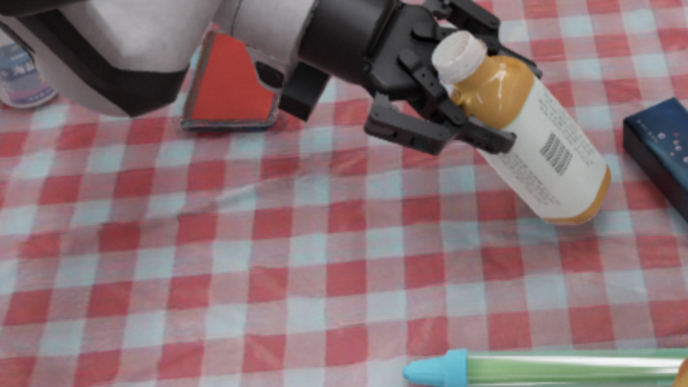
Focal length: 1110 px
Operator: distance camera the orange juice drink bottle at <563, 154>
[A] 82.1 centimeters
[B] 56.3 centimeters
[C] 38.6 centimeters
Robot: [A]
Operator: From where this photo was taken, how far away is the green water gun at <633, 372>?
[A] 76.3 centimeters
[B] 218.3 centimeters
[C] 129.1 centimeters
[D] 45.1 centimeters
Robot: [A]
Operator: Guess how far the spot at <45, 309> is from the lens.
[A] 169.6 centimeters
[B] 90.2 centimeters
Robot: [B]
